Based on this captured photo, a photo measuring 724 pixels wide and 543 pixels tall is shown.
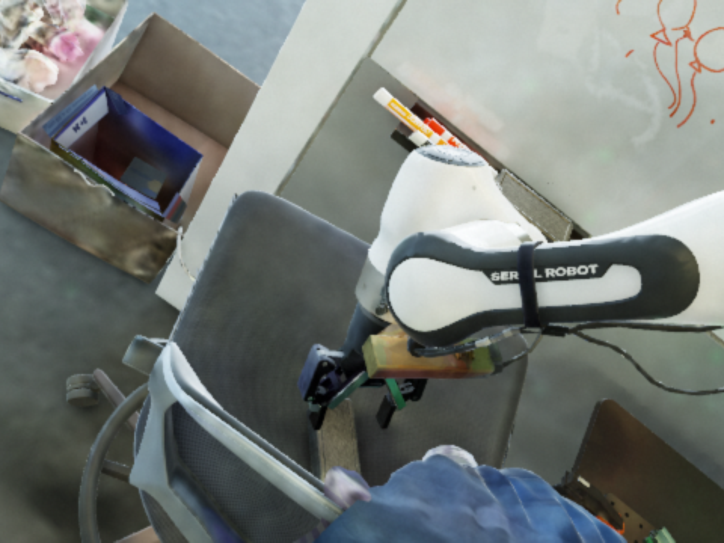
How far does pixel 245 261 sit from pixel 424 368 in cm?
34.2

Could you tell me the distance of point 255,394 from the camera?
0.94 m

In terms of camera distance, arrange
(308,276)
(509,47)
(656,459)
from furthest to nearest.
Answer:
(656,459)
(308,276)
(509,47)

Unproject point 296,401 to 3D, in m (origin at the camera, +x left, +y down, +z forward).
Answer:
(0.080, 0.159, 0.959)

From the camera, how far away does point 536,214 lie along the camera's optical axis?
1033mm

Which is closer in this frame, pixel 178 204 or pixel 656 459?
pixel 656 459

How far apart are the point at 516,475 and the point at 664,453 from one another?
0.62m

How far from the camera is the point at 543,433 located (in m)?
1.46

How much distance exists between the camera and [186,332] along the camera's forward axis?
3.044ft

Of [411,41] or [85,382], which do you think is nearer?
[411,41]

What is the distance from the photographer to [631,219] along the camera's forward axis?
103.5cm

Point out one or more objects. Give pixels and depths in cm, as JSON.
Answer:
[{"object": "blue box", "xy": [157, 166], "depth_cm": 173.6}, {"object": "orange marker", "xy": [412, 124], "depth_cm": 103.4}]

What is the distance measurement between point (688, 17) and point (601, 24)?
9.4 centimetres

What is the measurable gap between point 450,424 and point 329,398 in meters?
0.24

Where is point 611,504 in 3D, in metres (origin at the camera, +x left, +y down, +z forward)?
(-0.331, 0.309, 1.026)

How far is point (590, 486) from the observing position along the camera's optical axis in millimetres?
990

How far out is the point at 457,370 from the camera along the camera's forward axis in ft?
2.52

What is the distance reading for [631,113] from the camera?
929mm
